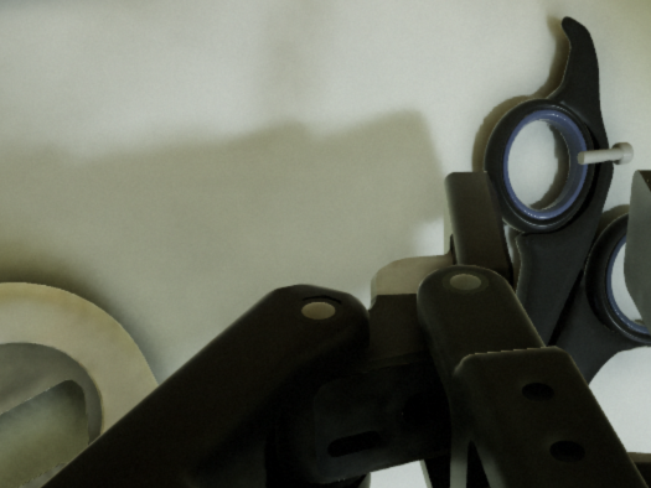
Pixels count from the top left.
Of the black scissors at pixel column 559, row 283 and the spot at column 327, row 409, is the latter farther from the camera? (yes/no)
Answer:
No.
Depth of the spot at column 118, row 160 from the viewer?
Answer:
Roughly 8 in.
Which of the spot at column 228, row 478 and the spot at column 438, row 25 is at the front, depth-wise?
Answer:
The spot at column 228, row 478.
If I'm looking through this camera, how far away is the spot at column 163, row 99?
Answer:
Roughly 8 in.
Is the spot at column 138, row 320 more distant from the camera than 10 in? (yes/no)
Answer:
No.
